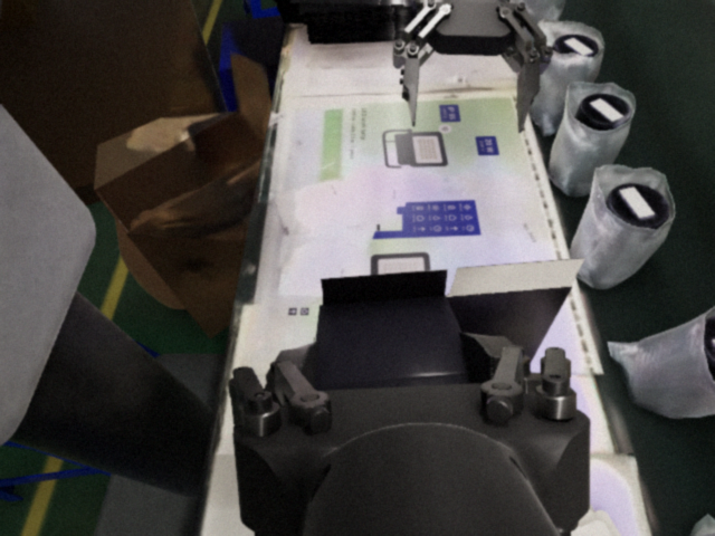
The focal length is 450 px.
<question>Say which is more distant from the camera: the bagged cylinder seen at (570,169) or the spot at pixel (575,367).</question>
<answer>The bagged cylinder seen at (570,169)</answer>
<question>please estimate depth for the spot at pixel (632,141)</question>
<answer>71.5 cm</answer>
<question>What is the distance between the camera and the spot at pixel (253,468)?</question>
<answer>11.1 cm</answer>
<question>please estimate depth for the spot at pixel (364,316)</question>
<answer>25.4 cm</answer>
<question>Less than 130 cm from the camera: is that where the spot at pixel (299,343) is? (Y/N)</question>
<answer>Y</answer>
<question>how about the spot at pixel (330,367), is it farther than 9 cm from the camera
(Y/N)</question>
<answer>Y</answer>
